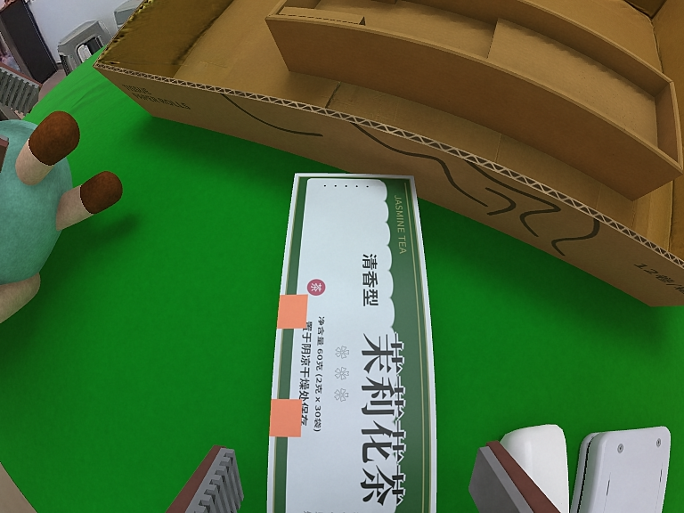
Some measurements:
* **measured depth of the long narrow cardboard box located at (x=460, y=52):** 13.5 cm.
* **true distance the long narrow cardboard box located at (x=460, y=52) to the point at (x=272, y=498):** 20.8 cm.
* **distance from camera to the point at (x=272, y=498):** 8.8 cm.
* **the point at (x=679, y=222) distance from the point at (x=535, y=93):** 15.0 cm.
